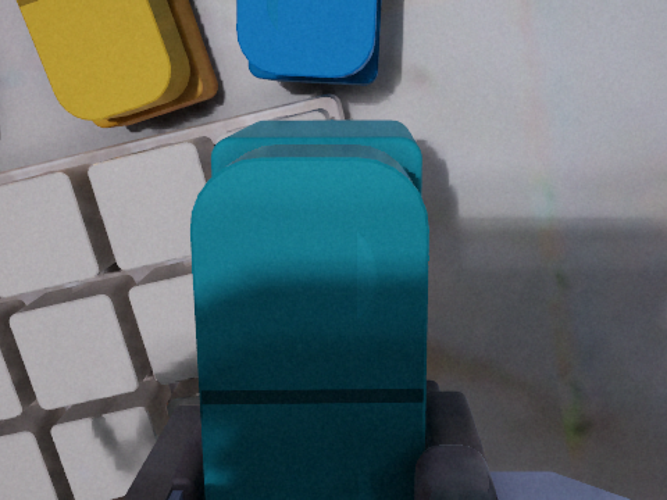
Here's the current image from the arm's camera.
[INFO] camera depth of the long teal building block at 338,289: 88mm
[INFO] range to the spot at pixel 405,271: 88mm
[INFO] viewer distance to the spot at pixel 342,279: 88mm
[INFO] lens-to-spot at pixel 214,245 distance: 88mm
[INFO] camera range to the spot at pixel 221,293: 89mm
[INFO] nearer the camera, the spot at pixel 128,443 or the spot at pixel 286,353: the spot at pixel 286,353
